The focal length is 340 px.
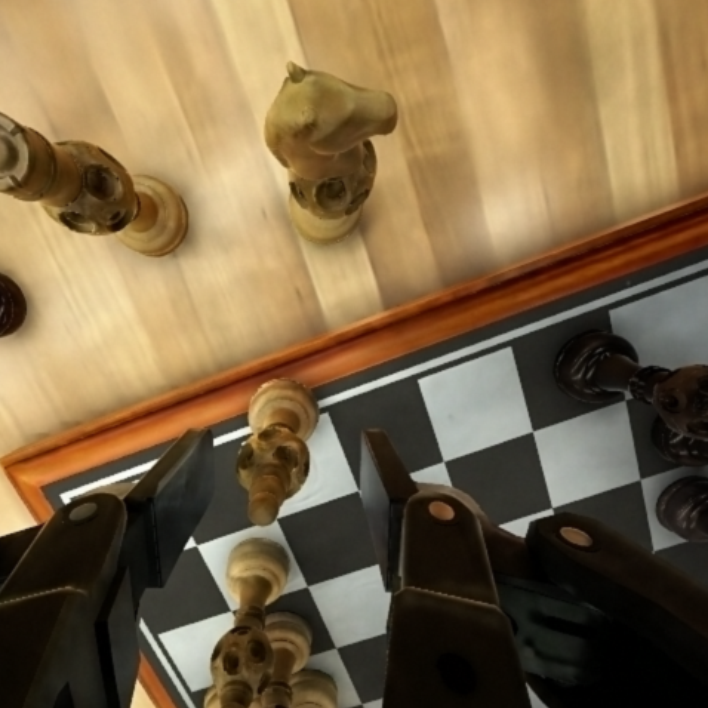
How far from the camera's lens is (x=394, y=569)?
6.9cm

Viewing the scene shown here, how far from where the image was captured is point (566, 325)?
14.8 cm

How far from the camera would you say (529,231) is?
0.159 meters

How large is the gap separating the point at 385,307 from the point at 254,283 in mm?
60

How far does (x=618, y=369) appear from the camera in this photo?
0.133 meters

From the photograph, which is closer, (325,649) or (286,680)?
(286,680)

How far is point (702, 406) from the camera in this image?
0.103 metres

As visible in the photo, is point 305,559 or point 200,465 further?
point 305,559

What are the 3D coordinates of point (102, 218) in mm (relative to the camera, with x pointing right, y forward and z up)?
(-72, 90, 38)

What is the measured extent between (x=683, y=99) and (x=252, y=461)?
0.214m

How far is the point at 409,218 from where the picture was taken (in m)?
0.151

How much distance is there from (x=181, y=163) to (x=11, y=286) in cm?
9.1

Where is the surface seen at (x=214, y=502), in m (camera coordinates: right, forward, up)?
(-0.064, 0.144, -0.067)

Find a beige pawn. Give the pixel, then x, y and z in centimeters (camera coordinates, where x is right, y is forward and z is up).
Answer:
(248, 677), at (-3.5, 10.2, -10.3)

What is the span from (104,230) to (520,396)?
16.3 cm

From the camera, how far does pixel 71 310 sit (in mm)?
139

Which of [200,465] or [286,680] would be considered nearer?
[200,465]

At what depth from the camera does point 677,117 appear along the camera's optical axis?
15.8cm
